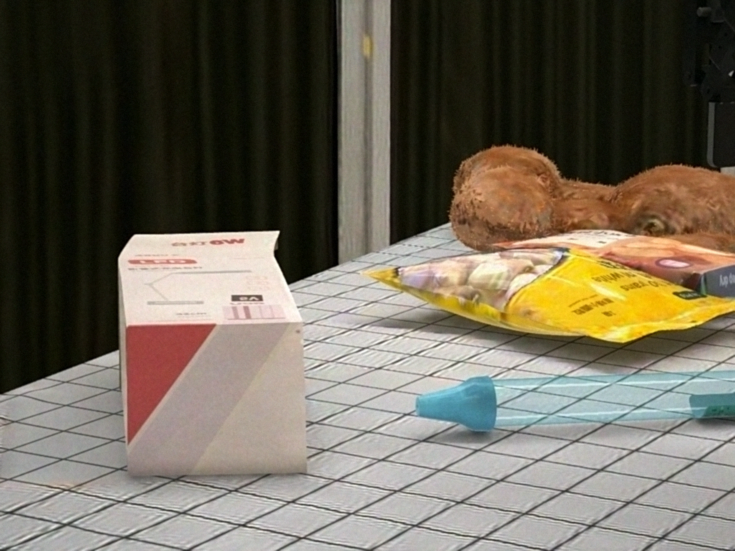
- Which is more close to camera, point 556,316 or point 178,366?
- point 178,366
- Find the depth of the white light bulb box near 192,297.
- about 3.9 ft
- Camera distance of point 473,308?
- about 4.9 ft
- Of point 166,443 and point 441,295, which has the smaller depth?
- point 166,443
